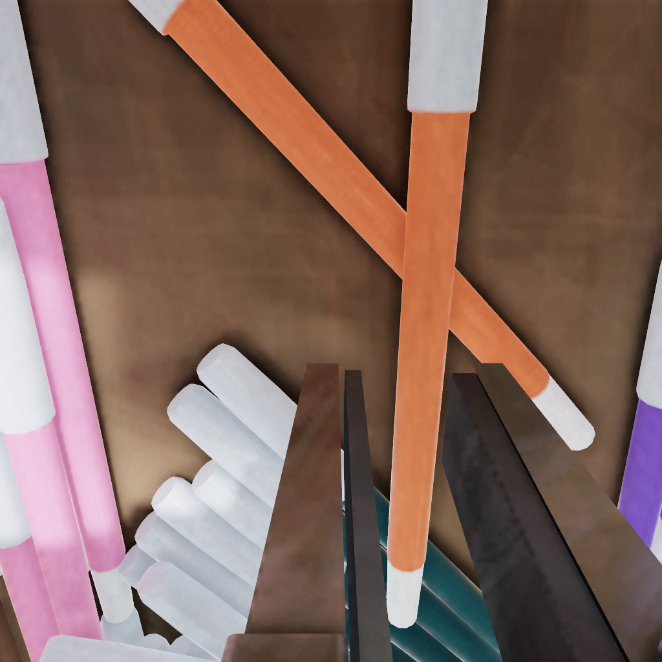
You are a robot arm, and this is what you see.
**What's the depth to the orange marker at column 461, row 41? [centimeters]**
7.1

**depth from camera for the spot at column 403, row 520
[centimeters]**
10.7

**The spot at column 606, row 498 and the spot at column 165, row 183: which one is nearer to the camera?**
spot at column 606, row 498

